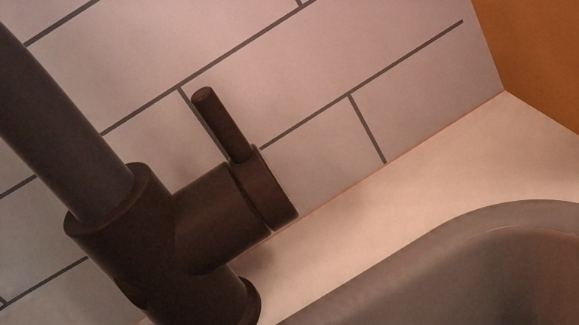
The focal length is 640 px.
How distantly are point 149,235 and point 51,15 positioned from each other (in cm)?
7.4

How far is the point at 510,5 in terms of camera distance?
0.670 ft

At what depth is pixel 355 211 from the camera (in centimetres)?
24.1

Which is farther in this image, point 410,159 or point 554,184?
point 410,159

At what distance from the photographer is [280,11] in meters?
0.21

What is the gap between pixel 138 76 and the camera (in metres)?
0.21

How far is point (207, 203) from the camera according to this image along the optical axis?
7.78 inches

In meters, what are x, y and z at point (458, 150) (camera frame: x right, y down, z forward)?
(0.063, -0.004, 0.238)

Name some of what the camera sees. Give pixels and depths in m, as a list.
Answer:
- tap lever (270,189): 0.197 m

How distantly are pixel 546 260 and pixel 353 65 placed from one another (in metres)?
0.09

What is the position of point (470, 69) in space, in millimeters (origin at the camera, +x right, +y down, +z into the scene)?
(69, -35, 244)

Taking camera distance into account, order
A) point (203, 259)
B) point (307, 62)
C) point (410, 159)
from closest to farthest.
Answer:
point (203, 259), point (307, 62), point (410, 159)

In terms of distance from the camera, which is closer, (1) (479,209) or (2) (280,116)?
(1) (479,209)

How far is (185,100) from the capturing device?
0.22m

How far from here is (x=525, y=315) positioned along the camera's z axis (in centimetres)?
21.4

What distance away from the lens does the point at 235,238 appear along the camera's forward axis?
199mm

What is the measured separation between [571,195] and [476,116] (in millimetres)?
61

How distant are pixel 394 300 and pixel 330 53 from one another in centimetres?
8.7
